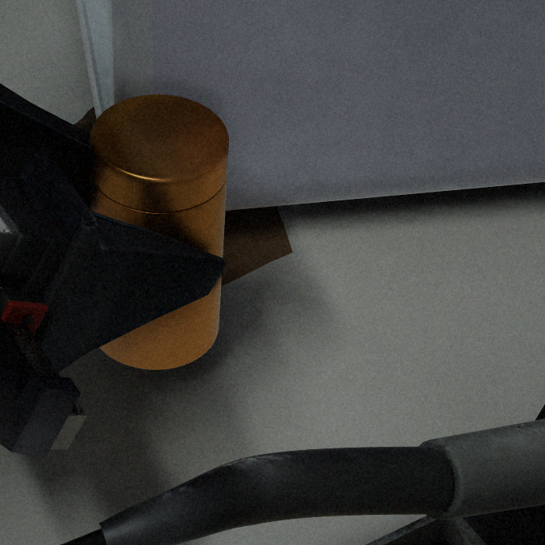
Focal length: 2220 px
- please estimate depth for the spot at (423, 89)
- 590 mm
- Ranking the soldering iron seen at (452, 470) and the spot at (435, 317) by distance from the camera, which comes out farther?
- The spot at (435, 317)
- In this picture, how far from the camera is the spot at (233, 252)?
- 617 mm
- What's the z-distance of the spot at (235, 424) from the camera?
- 569 mm
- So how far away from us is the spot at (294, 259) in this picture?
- 616 mm
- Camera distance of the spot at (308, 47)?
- 574 mm
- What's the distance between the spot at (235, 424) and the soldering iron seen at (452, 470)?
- 123 mm
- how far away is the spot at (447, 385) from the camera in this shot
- 581 mm
